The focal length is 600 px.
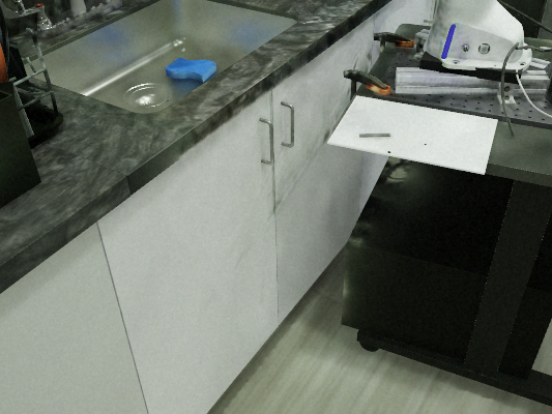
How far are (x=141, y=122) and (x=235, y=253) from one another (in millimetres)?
396

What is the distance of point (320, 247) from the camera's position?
1.737 m

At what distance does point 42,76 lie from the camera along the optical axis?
1.299 m

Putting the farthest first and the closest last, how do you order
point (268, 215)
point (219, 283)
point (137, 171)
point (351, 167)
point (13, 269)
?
point (351, 167) → point (268, 215) → point (219, 283) → point (137, 171) → point (13, 269)

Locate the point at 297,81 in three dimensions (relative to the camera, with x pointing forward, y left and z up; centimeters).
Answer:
(129.3, -4.6, 26.9)

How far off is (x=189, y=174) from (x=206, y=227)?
14.6 centimetres

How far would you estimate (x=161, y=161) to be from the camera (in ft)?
3.180

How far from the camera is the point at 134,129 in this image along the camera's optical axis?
3.326 feet

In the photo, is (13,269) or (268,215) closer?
(13,269)

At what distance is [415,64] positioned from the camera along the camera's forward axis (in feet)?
4.626

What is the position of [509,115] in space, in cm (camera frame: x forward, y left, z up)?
(122.1, -46.7, 18.4)

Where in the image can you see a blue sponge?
(189, 67)

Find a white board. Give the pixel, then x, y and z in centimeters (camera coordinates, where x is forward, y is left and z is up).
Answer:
(445,145), at (115.6, -32.3, 11.7)

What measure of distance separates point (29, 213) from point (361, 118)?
684 millimetres

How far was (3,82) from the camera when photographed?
2.859 feet

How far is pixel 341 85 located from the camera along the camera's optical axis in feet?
4.888

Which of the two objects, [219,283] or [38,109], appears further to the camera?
[219,283]

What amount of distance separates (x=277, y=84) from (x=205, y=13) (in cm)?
46.4

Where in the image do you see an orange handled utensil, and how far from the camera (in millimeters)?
(0, 76), 877 millimeters

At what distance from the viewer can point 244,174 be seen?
4.040 feet
